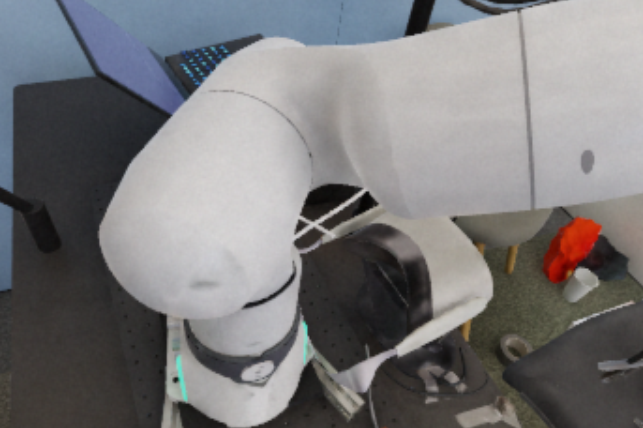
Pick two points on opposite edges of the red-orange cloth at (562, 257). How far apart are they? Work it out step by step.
True size ≈ 27.1 cm
Opposite edges: (549, 281), (586, 219)
Apparent size = √((586 − 549)² + (281 − 219)²) = 72 px
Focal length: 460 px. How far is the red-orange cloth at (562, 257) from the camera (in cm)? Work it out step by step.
Depth = focal length × true size ÷ apparent size = 460 × 27.1 ÷ 72 = 173.1 cm
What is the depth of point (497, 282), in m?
1.81
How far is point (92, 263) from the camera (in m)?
0.72
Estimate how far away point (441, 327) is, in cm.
50.3
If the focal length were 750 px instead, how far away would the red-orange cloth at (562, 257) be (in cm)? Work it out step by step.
Depth = focal length × true size ÷ apparent size = 750 × 27.1 ÷ 72 = 282.3 cm
